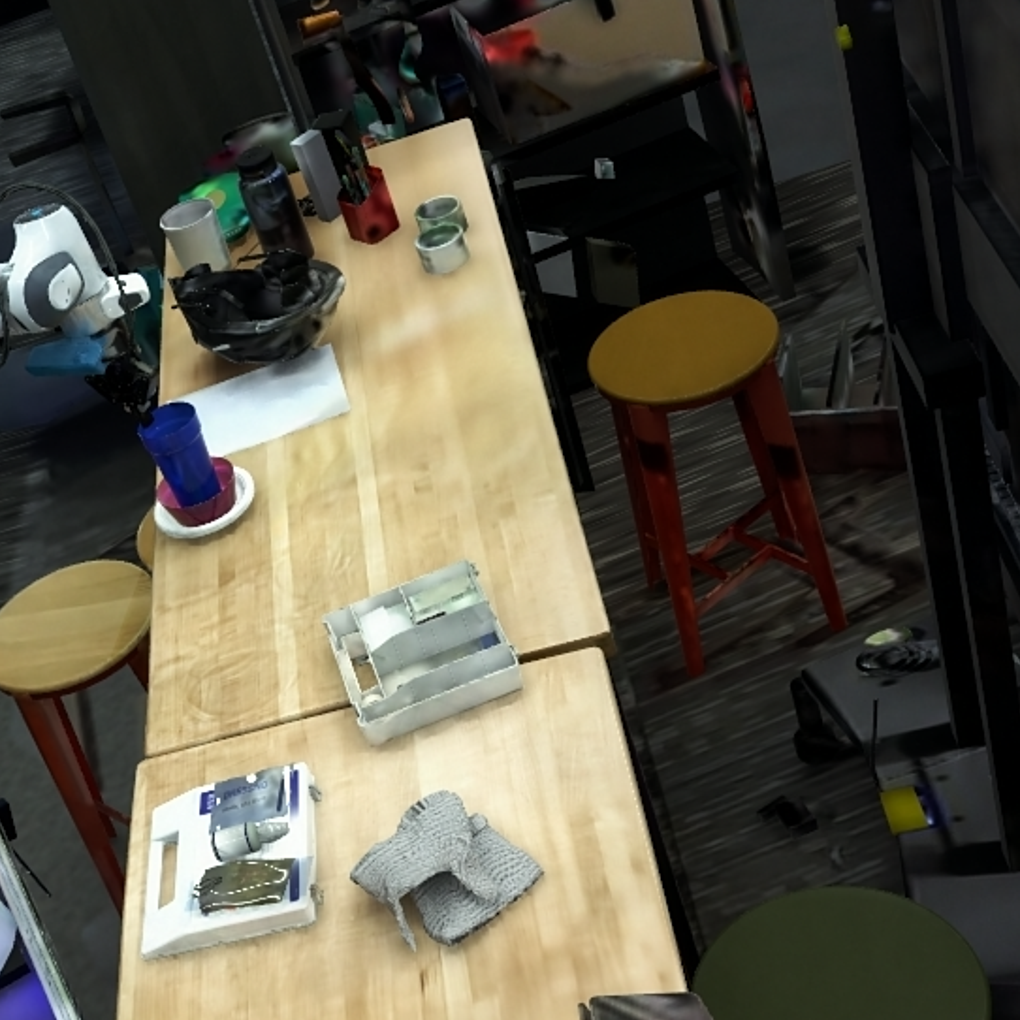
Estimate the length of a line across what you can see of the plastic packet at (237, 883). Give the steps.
Physical span ~ 14.2 cm
Opposite edges: (188, 890), (310, 873)
Span in pixels = sqrt((310 - 188)**2 + (890 - 873)**2) = 123 px
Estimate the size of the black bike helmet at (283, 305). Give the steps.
Physical span ~ 25.2 cm
Opposite edges: (186, 322), (340, 296)
Span in pixels = sqrt((340 - 186)**2 + (322 - 296)**2) = 156 px
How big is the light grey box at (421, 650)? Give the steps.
Physical span ~ 20.4 cm
Opposite edges: (343, 681), (498, 621)
Span in pixels = sqrt((498 - 343)**2 + (681 - 621)**2) = 166 px
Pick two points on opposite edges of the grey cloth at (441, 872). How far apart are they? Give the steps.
Physical span ~ 14.0 cm
Opposite edges: (397, 828), (489, 920)
Span in pixels = sqrt((489 - 397)**2 + (920 - 828)**2) = 130 px
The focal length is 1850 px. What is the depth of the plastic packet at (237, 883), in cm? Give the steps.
Distance from the camera = focal length * physical span / span in pixels = 1850 * 14.2 / 123 = 213.6 cm
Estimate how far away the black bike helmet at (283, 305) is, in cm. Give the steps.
Distance from the camera = focal length * physical span / span in pixels = 1850 * 25.2 / 156 = 298.8 cm
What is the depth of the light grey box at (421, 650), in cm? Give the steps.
Distance from the camera = focal length * physical span / span in pixels = 1850 * 20.4 / 166 = 227.3 cm
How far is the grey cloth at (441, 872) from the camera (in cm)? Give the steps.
Distance from the camera = focal length * physical span / span in pixels = 1850 * 14.0 / 130 = 199.2 cm
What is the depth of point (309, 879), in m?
2.036
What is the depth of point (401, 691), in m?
2.193
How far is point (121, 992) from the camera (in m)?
2.025
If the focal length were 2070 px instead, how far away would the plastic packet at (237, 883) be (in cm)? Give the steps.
Distance from the camera = focal length * physical span / span in pixels = 2070 * 14.2 / 123 = 239.0 cm
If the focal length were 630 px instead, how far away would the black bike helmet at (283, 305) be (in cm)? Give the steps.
Distance from the camera = focal length * physical span / span in pixels = 630 * 25.2 / 156 = 101.8 cm
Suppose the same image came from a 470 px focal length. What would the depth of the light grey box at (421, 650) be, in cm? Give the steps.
Distance from the camera = focal length * physical span / span in pixels = 470 * 20.4 / 166 = 57.8 cm
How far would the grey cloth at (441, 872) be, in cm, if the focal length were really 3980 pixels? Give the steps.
Distance from the camera = focal length * physical span / span in pixels = 3980 * 14.0 / 130 = 428.6 cm
